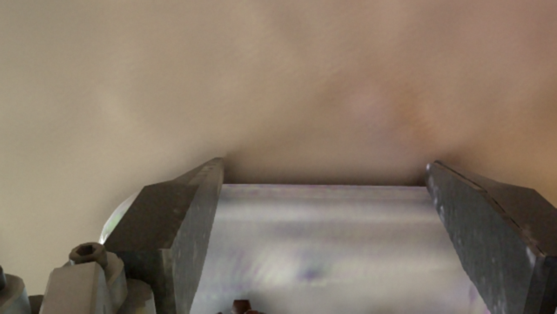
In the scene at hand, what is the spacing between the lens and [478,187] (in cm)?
10.0

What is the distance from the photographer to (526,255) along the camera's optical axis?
3.03 inches

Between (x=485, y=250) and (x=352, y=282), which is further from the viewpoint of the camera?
(x=352, y=282)

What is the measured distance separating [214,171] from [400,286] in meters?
0.070

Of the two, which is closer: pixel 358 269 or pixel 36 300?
pixel 36 300

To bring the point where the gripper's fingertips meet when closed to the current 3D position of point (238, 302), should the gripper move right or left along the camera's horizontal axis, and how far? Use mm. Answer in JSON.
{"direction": "left", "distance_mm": 26}

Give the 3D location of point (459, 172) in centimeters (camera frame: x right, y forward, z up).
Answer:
(4.6, 11.3, -0.4)

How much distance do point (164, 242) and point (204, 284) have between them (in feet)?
0.230

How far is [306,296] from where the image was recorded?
0.143 metres

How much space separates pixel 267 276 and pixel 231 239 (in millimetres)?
17

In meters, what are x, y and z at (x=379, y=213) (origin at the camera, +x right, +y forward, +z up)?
(0.029, 0.130, -0.016)

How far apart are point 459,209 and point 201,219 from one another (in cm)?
6.1

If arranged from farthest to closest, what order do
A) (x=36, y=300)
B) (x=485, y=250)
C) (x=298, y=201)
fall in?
(x=298, y=201) → (x=485, y=250) → (x=36, y=300)

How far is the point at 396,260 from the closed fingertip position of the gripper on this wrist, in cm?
3.7

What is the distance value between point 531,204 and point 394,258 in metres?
0.054

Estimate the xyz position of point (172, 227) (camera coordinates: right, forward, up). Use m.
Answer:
(-0.019, 0.082, -0.013)

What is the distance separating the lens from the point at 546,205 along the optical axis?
3.55 inches

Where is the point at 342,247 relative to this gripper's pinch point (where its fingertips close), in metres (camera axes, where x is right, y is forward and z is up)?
(0.006, 0.002, -0.024)

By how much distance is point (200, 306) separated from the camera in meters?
0.145

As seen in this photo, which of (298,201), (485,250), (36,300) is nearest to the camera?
(36,300)

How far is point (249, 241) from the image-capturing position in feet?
0.450

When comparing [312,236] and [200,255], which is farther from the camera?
[312,236]

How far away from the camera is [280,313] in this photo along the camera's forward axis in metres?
0.145

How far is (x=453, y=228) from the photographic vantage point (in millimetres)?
110

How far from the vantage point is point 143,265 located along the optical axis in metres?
0.076
